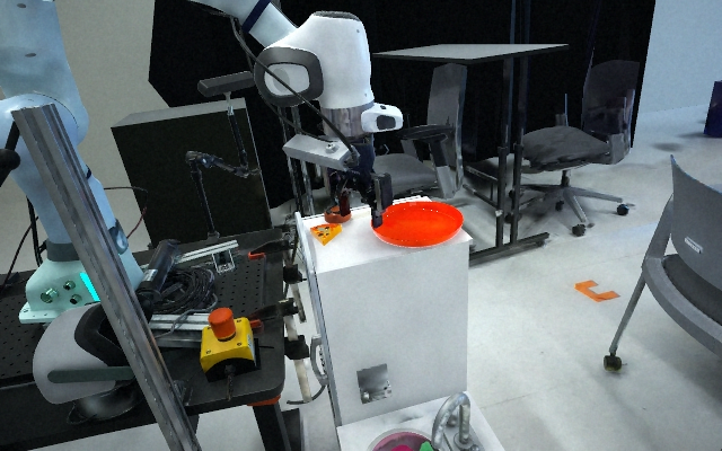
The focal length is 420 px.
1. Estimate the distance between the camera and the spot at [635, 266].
2.06 m
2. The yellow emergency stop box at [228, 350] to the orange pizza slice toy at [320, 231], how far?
0.29 m
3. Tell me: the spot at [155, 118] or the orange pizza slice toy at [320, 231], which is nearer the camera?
the orange pizza slice toy at [320, 231]
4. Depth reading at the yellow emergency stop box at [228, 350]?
0.65 m
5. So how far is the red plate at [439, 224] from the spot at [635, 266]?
1.71 m
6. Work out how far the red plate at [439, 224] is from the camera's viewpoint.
0.85 m
